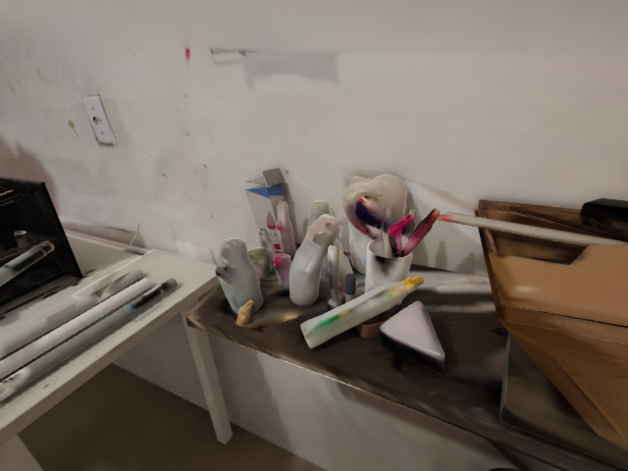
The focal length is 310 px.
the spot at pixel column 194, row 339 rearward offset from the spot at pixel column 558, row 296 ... 67 cm.
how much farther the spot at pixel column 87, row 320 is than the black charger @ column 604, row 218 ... 25 cm.
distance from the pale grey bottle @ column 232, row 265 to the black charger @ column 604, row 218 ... 48 cm.
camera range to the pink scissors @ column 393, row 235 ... 43 cm.
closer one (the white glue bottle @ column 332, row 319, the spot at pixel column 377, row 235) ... The white glue bottle @ column 332, row 319.
